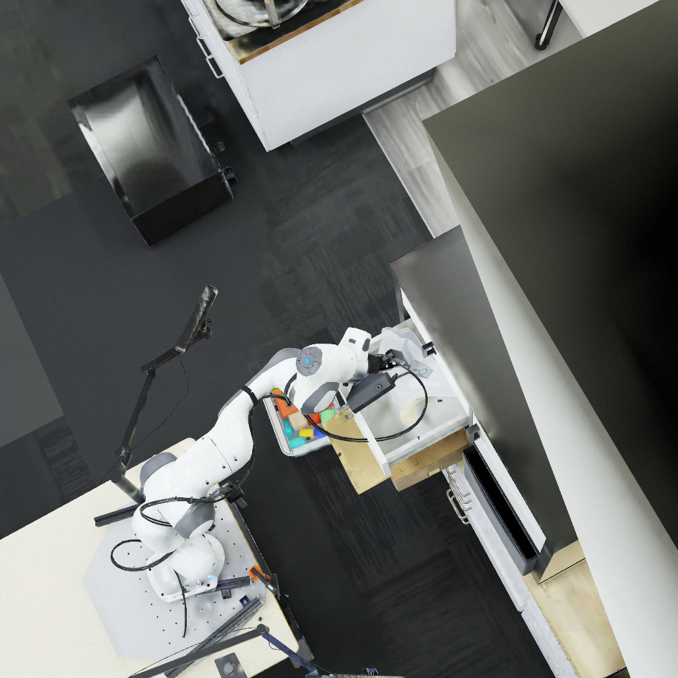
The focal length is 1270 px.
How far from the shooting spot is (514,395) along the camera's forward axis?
2854mm

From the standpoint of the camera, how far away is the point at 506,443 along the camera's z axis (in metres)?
2.825

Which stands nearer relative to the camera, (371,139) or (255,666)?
(255,666)

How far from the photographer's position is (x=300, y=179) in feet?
15.881

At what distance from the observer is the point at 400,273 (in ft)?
9.732

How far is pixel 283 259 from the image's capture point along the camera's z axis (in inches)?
186.95

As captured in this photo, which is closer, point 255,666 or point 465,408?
point 465,408

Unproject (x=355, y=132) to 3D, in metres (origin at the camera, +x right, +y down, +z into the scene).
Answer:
(0.062, -0.793, 4.876)

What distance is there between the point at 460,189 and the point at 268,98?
9.121ft

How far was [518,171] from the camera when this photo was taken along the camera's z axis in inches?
68.55

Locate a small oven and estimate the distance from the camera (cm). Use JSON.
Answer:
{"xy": [140, 171], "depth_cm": 457.6}

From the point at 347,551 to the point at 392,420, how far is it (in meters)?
1.315

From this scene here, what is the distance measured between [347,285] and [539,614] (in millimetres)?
1580

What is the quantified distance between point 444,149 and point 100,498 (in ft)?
7.375

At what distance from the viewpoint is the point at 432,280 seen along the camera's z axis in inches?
116.27

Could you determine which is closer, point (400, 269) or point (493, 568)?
point (400, 269)

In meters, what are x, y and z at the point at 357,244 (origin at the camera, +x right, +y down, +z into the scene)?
(0.070, -0.352, 4.741)

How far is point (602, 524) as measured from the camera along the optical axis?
1.979 metres
